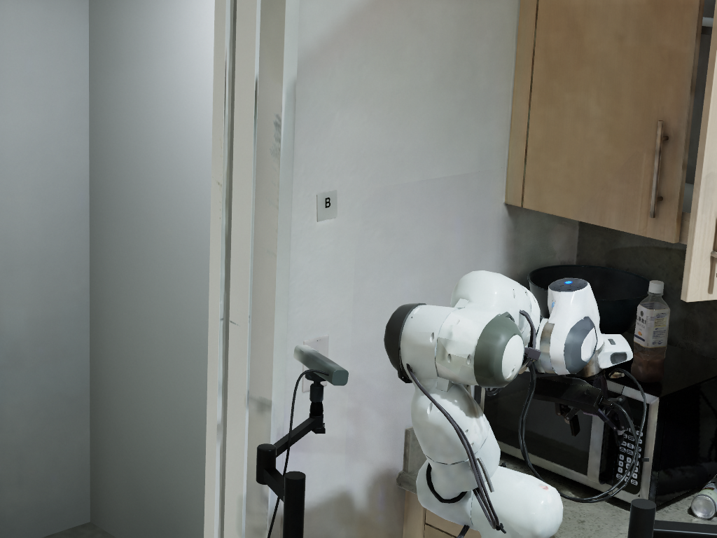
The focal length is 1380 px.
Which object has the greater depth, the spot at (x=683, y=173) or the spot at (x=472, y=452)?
spot at (x=683, y=173)

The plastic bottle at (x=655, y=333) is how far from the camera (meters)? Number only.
2.89

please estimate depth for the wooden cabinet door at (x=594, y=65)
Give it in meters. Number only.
2.93

